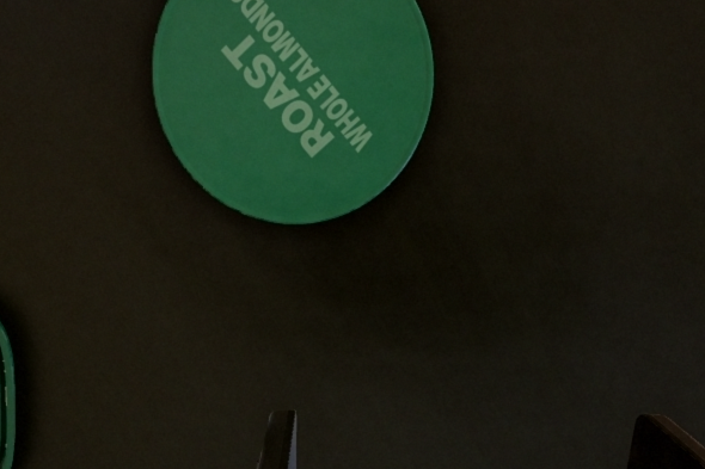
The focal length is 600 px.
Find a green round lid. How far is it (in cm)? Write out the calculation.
Position in the image: (328, 61)
Edge pixels: (154, 100), (431, 100)
Apparent span = 431 − 154 = 277 px
Physical span ≈ 8.8 cm
Depth = focal length × physical span ÷ apparent span = 600 × 8.8 ÷ 277 = 19.1 cm
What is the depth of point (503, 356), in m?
0.216
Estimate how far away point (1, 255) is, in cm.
21.1
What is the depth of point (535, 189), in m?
0.200
